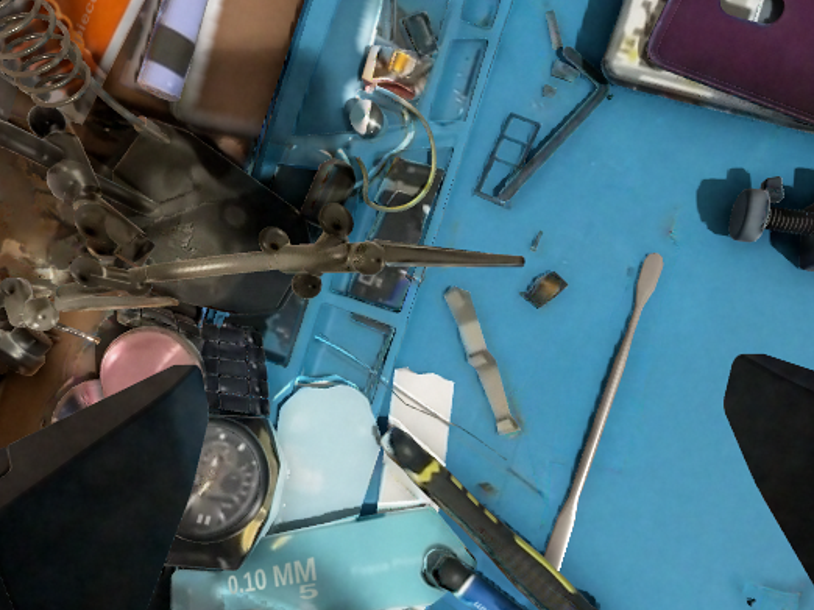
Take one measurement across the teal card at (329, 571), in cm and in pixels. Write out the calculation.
Physical span ≈ 12.2 cm
Opposite edges: (170, 597), (467, 549)
Apparent span = √((467 − 170)² + (597 − 549)²) = 301 px
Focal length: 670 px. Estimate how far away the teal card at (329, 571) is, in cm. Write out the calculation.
Distance from the camera = focal length × physical span / apparent span = 670 × 12.2 / 301 = 27.2 cm
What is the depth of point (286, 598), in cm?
27.0
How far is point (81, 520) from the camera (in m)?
0.075
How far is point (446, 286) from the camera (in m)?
0.282
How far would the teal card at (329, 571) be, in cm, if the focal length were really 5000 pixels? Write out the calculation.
Distance from the camera = focal length × physical span / apparent span = 5000 × 12.2 / 301 = 202.7 cm
